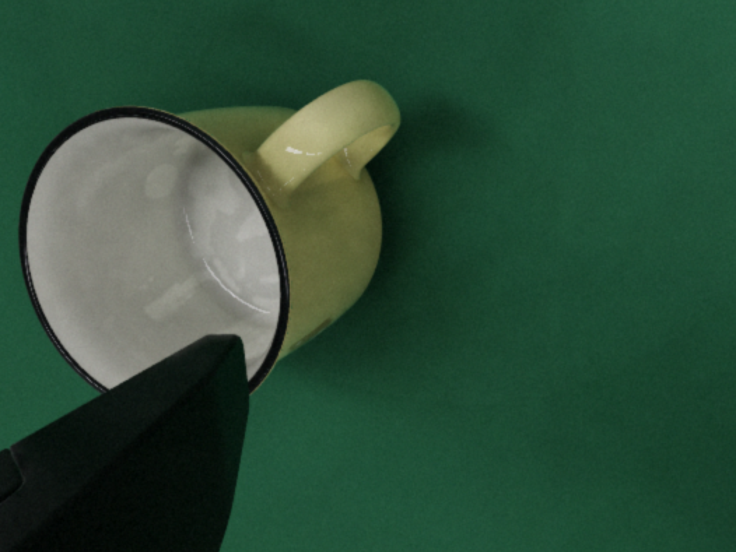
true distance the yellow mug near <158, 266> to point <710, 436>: 0.207 metres
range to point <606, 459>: 0.320 metres
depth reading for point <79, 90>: 0.376 metres
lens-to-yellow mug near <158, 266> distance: 0.344 metres
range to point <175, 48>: 0.354 metres
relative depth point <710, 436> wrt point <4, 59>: -0.082 metres
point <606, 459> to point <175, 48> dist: 0.221 metres
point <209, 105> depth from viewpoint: 0.354 metres
